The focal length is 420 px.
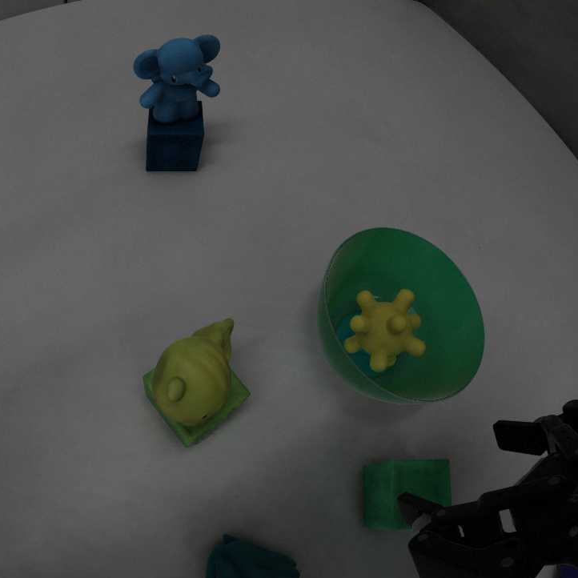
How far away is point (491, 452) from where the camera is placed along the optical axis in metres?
0.37

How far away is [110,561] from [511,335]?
48.0 cm

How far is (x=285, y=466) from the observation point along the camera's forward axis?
1.025 feet

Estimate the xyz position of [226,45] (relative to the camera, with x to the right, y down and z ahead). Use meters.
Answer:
(-0.097, -0.367, 0.552)

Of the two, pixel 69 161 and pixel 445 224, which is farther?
pixel 445 224

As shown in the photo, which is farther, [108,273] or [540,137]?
[540,137]

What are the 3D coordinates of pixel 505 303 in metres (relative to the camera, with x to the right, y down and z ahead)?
(0.271, 0.015, 0.474)

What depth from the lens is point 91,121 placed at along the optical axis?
0.41 metres

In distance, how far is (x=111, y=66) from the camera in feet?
1.53

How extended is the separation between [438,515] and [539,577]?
319 millimetres

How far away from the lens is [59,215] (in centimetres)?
35.3

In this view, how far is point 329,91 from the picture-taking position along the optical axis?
0.56 m

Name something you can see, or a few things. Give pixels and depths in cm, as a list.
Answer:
- yellow spiky toy [387, 331]: 33.4 cm
- teal toy [239, 571]: 22.3 cm
- light blue toy [177, 98]: 34.5 cm

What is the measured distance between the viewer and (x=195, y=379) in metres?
0.19

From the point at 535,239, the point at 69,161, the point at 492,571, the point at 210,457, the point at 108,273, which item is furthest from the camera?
the point at 535,239

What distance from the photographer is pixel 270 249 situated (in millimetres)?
404

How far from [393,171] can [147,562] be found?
1.654 ft

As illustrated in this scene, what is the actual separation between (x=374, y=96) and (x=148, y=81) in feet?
1.10
